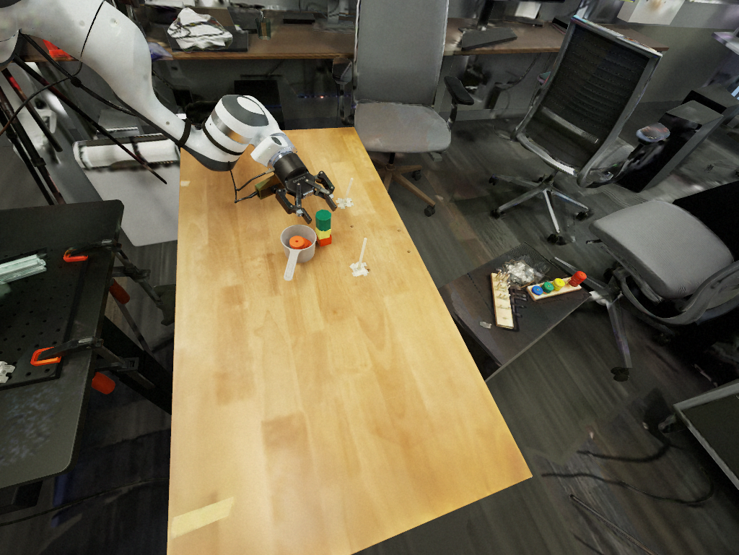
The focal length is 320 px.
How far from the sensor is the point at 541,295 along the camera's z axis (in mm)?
1141

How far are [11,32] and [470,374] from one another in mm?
957

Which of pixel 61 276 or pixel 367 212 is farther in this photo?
pixel 367 212

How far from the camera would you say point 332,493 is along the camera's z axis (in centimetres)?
53.3

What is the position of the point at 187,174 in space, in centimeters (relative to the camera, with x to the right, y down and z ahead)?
(-54.5, -30.9, 96.7)

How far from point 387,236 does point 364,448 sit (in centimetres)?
53.6

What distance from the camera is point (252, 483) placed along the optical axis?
52.9 centimetres

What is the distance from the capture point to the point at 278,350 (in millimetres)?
670

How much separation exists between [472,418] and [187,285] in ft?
2.227

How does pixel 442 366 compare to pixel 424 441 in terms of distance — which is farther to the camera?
pixel 442 366

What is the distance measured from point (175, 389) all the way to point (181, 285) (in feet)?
0.792

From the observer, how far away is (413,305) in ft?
2.546

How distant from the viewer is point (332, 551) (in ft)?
1.606

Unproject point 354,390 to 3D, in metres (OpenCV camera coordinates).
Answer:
(-0.029, 0.224, 0.639)

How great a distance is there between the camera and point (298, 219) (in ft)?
2.974

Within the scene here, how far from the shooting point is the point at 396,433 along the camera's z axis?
59.9 centimetres

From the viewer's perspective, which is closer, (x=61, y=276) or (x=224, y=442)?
(x=224, y=442)
